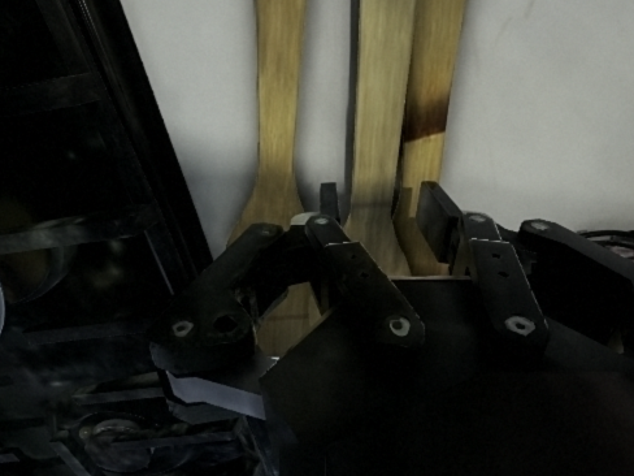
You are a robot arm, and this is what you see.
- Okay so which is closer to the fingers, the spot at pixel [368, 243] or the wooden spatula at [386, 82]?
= spot at pixel [368, 243]
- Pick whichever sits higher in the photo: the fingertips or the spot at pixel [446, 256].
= the fingertips
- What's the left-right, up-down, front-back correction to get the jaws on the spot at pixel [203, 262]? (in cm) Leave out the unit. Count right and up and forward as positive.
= -9.6, -4.9, 2.1
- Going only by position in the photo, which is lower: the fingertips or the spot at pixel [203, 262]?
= the spot at pixel [203, 262]
